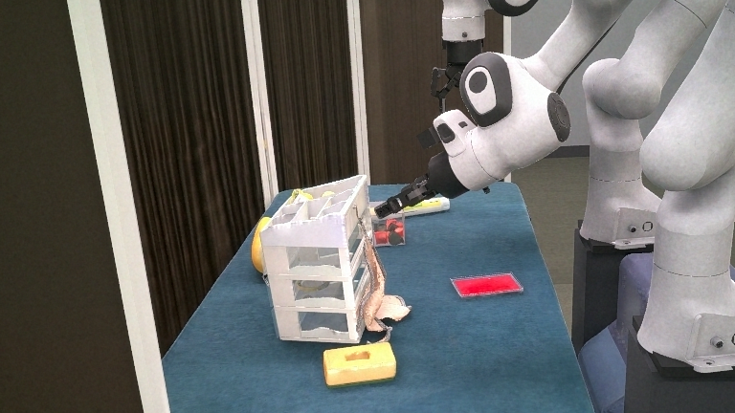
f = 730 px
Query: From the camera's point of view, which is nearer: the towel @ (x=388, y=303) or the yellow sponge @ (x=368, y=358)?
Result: yellow sponge
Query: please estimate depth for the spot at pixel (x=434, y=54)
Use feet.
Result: 8.1
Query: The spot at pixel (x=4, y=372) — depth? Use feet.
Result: 2.7
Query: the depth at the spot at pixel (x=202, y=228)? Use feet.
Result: 6.7
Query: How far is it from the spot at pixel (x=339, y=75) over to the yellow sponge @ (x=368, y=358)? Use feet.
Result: 4.7
